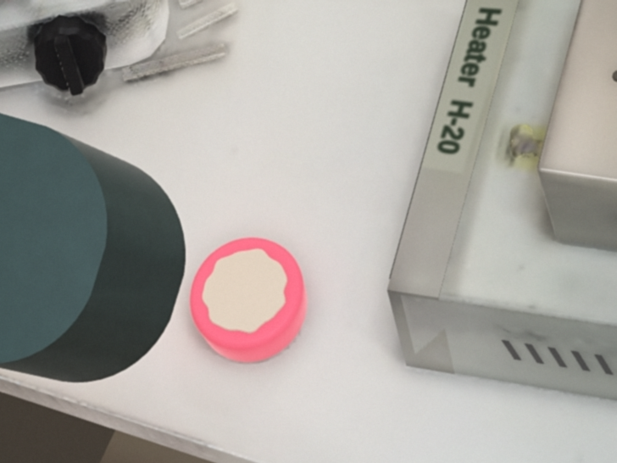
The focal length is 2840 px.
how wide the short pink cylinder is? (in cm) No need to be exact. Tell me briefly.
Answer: Something like 5 centimeters.
